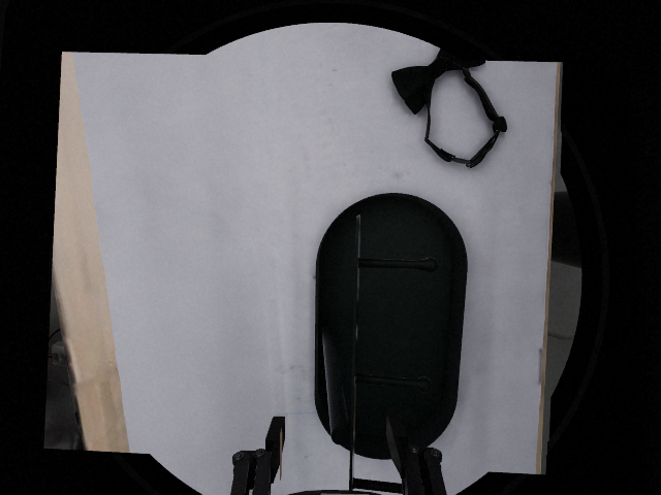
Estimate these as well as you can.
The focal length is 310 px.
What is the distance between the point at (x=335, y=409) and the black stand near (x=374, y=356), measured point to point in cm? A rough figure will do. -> 18 cm
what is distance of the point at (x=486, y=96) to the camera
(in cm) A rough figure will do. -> 32 cm or so.
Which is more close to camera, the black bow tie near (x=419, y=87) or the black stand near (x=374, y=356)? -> The black bow tie is closer to the camera.
